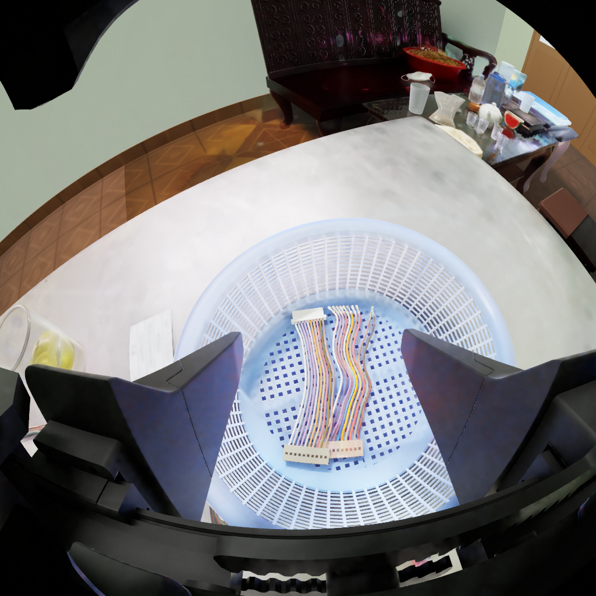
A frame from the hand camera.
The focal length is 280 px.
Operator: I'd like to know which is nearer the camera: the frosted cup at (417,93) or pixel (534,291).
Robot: Pixel (534,291).
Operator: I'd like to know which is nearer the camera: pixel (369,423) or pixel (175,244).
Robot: Pixel (369,423).
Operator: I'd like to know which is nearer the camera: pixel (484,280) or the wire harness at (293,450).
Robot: The wire harness at (293,450).
